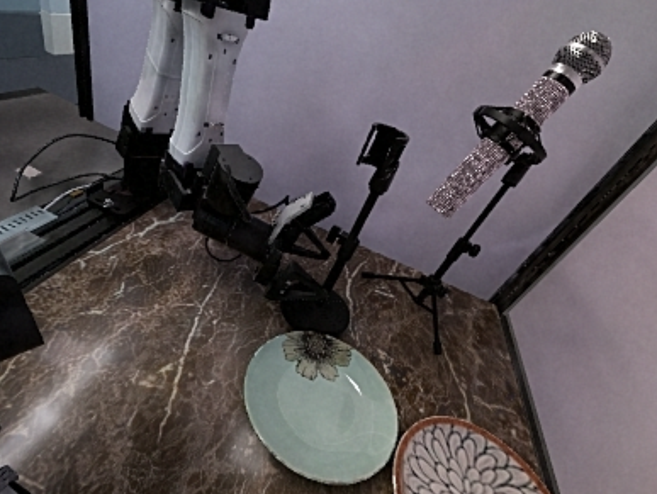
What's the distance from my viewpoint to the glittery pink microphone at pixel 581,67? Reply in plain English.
425 mm or so.
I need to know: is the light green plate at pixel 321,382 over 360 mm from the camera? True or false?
True
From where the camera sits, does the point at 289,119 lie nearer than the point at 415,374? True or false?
False
